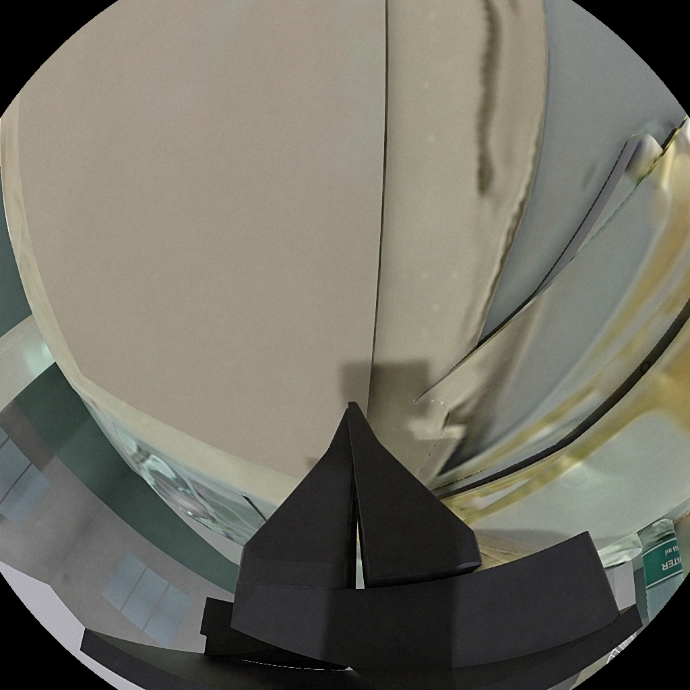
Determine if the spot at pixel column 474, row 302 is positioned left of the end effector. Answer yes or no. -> No.
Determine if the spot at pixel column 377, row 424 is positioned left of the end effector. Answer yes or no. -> No.
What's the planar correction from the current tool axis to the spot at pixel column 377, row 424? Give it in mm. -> It's 16 millimeters right and 40 millimeters down.
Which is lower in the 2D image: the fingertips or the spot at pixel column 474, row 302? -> In the 2D image, the fingertips appear lower than the spot at pixel column 474, row 302.
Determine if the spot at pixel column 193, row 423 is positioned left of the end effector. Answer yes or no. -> Yes.
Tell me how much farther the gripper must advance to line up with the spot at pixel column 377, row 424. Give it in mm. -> 31 millimeters along the approach axis.
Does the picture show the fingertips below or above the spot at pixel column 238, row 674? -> In the picture, the fingertips are above the spot at pixel column 238, row 674.
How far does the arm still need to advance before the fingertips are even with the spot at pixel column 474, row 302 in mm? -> About 23 millimeters.
